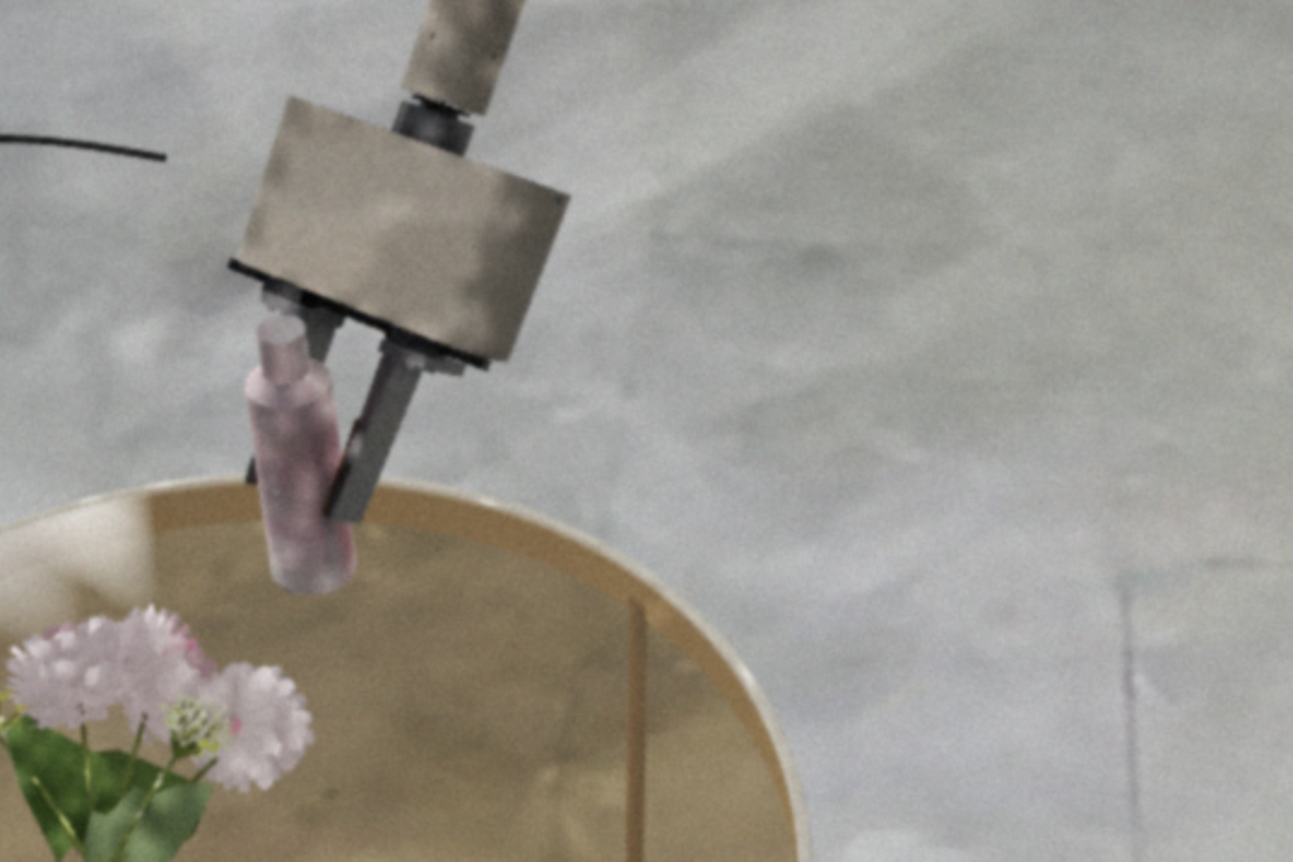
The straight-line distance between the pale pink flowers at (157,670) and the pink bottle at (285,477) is 0.6 feet.
